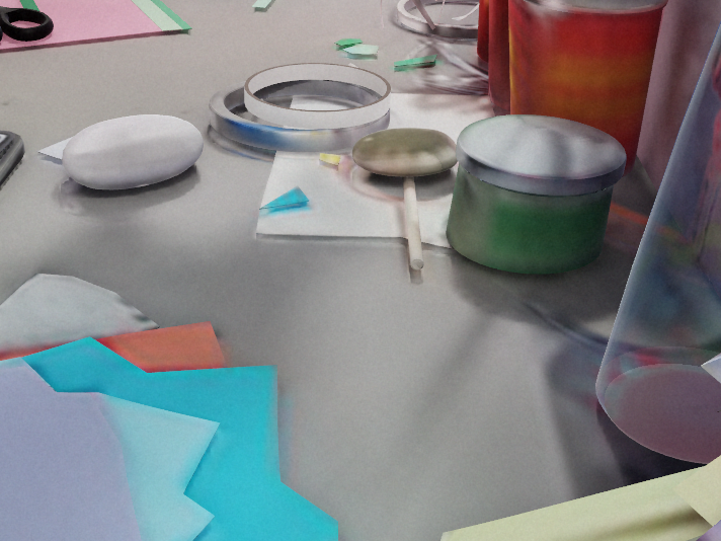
point [209, 410]/the white computer mouse at pixel [134, 159] farther from lens	the white computer mouse at pixel [134, 159]
the green jar at pixel [579, 230] camera depth	45.8 centimeters
point [256, 419] compared to point [559, 138], nearer	point [256, 419]
point [121, 130] z-depth	52.1 centimeters
point [634, 77] range from camera	52.2 centimeters
point [603, 88] camera range	51.7 centimeters
point [468, 171] z distance from camera	45.7 centimeters
